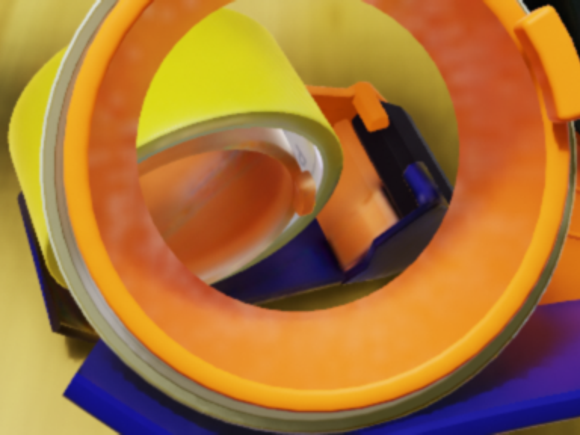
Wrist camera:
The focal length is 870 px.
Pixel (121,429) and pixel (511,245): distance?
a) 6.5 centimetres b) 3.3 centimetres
a
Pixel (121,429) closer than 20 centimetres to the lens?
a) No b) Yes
b
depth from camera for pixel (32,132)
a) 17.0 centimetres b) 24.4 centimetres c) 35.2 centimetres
b
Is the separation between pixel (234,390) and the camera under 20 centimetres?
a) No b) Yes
b
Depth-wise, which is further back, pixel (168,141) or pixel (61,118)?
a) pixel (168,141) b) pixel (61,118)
a
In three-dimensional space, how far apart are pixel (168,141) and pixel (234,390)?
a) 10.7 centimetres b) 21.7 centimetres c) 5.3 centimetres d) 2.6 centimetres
a
